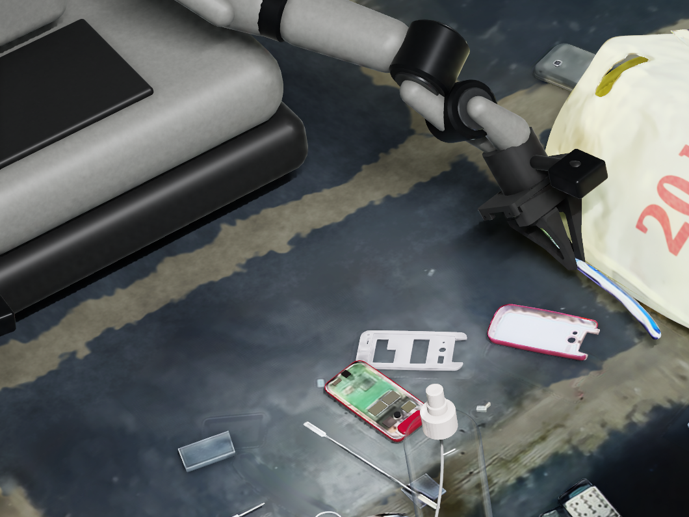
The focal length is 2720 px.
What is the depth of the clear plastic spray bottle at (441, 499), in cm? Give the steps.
Actual size ≈ 6.8 cm
Opposite edges: (413, 504), (489, 493)
Size in pixels = √((489 - 413)² + (504 - 493)²) = 77 px
Depth = focal length × actual size / size in pixels = 2720 × 6.8 / 77 = 240.2 cm
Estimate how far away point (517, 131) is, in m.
2.653
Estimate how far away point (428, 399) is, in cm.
234.6
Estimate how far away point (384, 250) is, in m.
2.805
